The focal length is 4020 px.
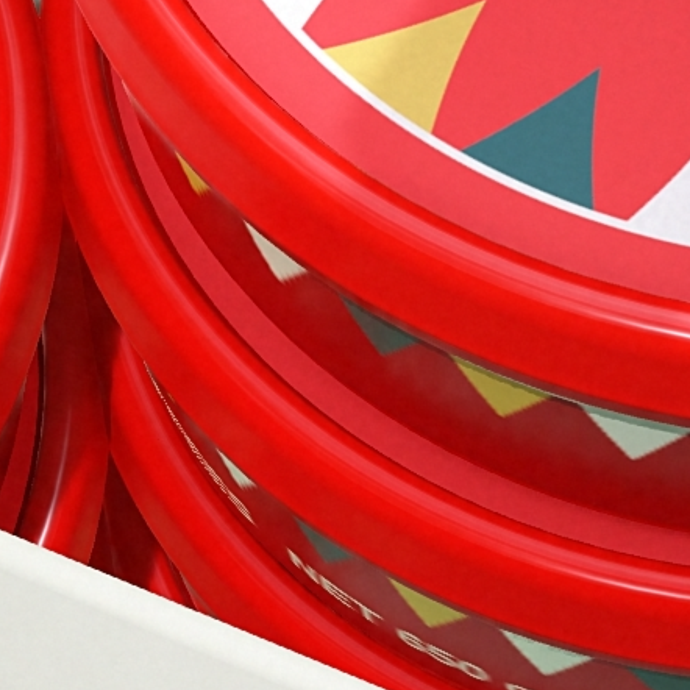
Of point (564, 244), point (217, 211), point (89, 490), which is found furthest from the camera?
point (89, 490)

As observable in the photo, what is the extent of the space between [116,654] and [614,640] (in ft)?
1.04

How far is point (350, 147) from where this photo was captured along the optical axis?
1.830ft

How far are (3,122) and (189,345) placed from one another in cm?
5.1

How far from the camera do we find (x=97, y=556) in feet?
2.43

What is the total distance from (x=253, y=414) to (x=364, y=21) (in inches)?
2.72

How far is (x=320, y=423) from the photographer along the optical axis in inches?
23.76

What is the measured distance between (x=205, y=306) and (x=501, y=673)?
0.07m

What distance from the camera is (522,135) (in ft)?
1.83

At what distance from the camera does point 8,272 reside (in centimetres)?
61.9

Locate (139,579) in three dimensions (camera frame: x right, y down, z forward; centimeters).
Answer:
(-3.8, 4.3, 73.7)

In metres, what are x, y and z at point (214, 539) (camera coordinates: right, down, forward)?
(-0.022, 0.032, 0.667)

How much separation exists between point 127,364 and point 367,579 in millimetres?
77

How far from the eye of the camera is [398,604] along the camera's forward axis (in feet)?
2.06

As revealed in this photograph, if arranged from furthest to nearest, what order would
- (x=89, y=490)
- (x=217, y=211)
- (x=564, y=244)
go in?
(x=89, y=490), (x=217, y=211), (x=564, y=244)

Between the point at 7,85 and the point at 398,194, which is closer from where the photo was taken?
the point at 398,194

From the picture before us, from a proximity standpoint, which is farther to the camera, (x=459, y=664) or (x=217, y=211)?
(x=459, y=664)

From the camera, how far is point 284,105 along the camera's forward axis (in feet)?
1.84

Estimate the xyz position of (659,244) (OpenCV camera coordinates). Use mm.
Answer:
(43, -14, 548)

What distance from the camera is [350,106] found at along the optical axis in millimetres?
562

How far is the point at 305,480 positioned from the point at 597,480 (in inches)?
1.90

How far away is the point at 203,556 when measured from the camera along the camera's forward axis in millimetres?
669

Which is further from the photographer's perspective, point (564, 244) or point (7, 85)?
point (7, 85)
